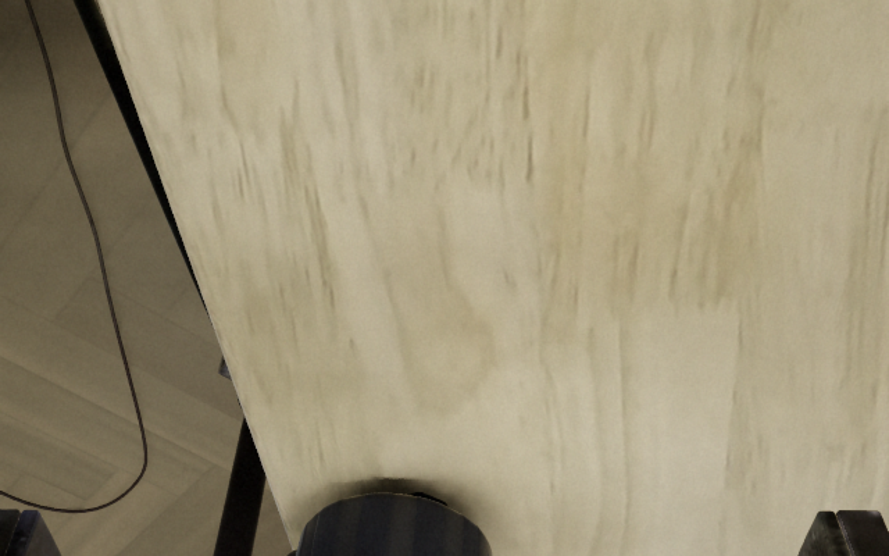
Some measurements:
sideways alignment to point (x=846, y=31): Right: 0.085 m
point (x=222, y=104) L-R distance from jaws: Left: 0.048 m
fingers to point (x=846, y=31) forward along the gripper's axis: 0.109 m
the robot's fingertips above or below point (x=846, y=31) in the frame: Below
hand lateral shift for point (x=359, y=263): Left: 0.020 m
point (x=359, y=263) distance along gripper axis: 0.109 m
